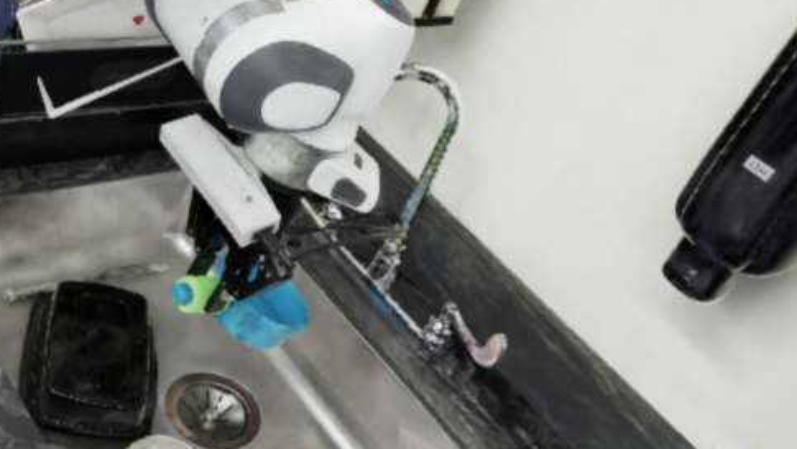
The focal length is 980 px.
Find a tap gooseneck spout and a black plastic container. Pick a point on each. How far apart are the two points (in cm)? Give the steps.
Tap gooseneck spout: at (454, 125), depth ≈ 102.5 cm
Black plastic container: at (112, 384), depth ≈ 105.8 cm
Gap across the image ≈ 45.4 cm
Depth gap = 105.8 - 102.5 = 3.3 cm
Straight-line distance = √(gap across the image² + depth gap²) = √(45.4² + 3.3²) = 45.5 cm
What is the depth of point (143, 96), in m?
1.172
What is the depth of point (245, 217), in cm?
78.9
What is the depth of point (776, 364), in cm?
89.5
